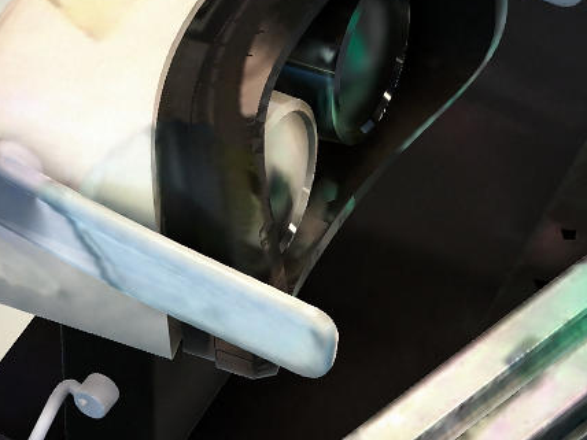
Query: Find the distance between the spot at column 554, row 145 and the camera. Use inches. Just the number.
Result: 42.3
Query: does the camera sit more than 30in from the spot at column 535, row 230
Result: Yep
Query: Work out how far the spot at column 375, row 135 is from the camera's viewpoint. Use inches. Just the number.
Result: 37.2
Query: Find the distance between the spot at column 517, row 174 and the camera. Use inches. Just the number.
Result: 41.9
